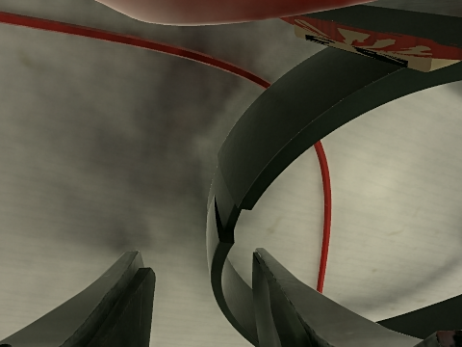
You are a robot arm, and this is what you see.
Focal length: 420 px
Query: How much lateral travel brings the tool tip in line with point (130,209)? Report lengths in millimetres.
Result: Left by 22mm
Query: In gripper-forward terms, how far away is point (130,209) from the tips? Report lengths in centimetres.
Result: About 1.0cm
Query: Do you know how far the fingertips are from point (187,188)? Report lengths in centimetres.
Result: About 1.8cm
